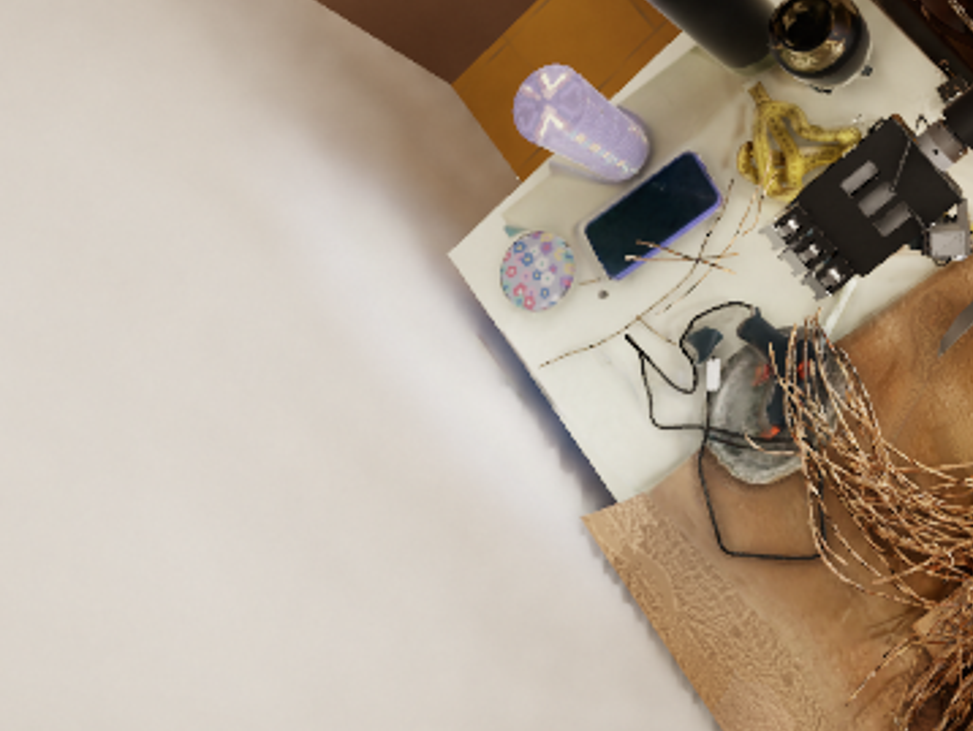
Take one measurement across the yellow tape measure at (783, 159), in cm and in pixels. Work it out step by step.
Real size: about 10.1 cm
Edge pixels: (767, 195), (804, 114)
Size in the image = sqrt((804 - 767)^2 + (195 - 114)^2) = 89 px
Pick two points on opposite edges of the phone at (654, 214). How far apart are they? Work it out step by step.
Real size: about 15.9 cm
Edge pixels: (598, 255), (710, 174)
Size in the image = sqrt((710 - 598)^2 + (255 - 174)^2) = 138 px
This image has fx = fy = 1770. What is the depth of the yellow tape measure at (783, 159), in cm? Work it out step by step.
Depth = focal length * real size / size in the image = 1770 * 10.1 / 89 = 200.9 cm
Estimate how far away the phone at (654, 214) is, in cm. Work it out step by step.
Depth = focal length * real size / size in the image = 1770 * 15.9 / 138 = 203.9 cm
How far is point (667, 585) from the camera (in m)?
1.866
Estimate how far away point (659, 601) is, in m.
1.851
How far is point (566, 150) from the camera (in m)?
1.913
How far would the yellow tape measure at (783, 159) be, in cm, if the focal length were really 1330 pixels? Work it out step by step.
Depth = focal length * real size / size in the image = 1330 * 10.1 / 89 = 150.9 cm
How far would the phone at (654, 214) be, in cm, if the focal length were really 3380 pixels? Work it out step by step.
Depth = focal length * real size / size in the image = 3380 * 15.9 / 138 = 389.4 cm
